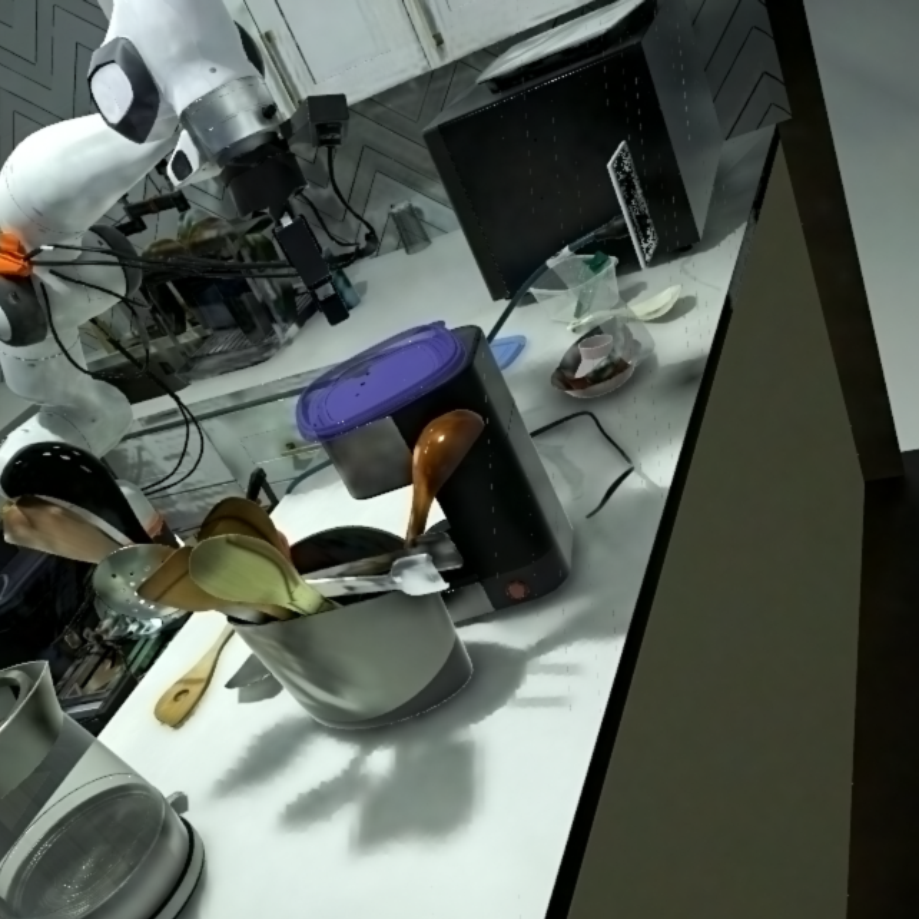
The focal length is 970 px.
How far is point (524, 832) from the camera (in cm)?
74.6
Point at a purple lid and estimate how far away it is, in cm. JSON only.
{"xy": [384, 391], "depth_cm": 89.0}
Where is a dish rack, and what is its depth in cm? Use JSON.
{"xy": [259, 325], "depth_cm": 211.8}
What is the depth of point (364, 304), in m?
2.134
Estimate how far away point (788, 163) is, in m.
2.020
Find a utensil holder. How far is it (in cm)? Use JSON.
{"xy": [374, 662], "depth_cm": 86.5}
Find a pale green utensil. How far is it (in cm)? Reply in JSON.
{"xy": [252, 564], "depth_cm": 74.9}
